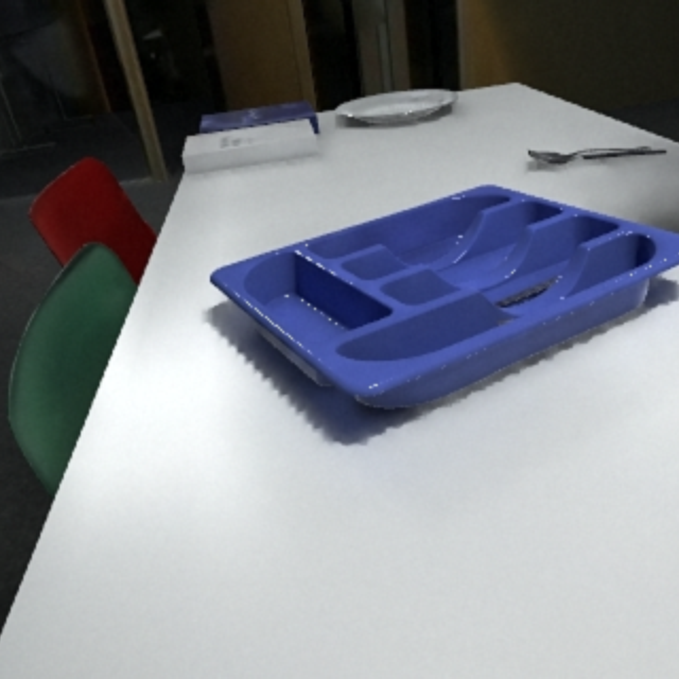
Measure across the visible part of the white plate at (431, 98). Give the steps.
True span ≈ 25.3 cm
Opposite edges: (335, 114), (457, 98)
Span in the image = sqrt((457 - 335)^2 + (114 - 98)^2) = 123 px
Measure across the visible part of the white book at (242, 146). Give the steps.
True span ≈ 23.2 cm
Opposite edges: (182, 156), (315, 136)
Span in the image = sqrt((315 - 182)^2 + (156 - 136)^2) = 134 px
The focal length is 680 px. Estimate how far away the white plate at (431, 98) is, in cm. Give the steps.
Distance = focal length * true span / span in the image = 680 * 25.3 / 123 = 139.9 cm
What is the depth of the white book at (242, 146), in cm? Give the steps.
Distance = focal length * true span / span in the image = 680 * 23.2 / 134 = 117.7 cm
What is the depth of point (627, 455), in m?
0.410
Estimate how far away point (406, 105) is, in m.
1.494
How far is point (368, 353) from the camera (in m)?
0.498
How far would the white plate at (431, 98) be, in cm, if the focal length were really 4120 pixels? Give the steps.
Distance = focal length * true span / span in the image = 4120 * 25.3 / 123 = 847.4 cm
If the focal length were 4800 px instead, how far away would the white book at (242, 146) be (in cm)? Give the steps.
Distance = focal length * true span / span in the image = 4800 * 23.2 / 134 = 831.0 cm
